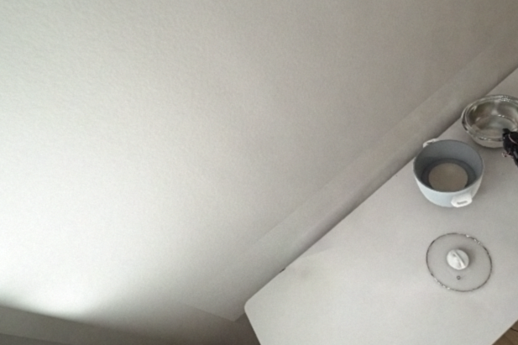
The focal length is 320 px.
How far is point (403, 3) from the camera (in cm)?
85.9
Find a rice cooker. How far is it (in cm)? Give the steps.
Position in the image: (461, 164)
Opposite edges: (432, 202), (462, 141)
Apparent size = sqrt((462 - 432)^2 + (202 - 141)^2) = 68 px
Physical size ≈ 23.5 cm
Distance from the camera = focal length * physical size / apparent size = 320 * 23.5 / 68 = 110.6 cm
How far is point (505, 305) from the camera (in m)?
0.933
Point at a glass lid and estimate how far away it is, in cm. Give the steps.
Position in the image: (452, 269)
Opposite edges: (459, 233), (459, 291)
Apparent size = 291 - 233 = 58 px
Physical size ≈ 19.0 cm
Distance from the camera = focal length * physical size / apparent size = 320 * 19.0 / 58 = 104.8 cm
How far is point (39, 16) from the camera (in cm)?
49.3
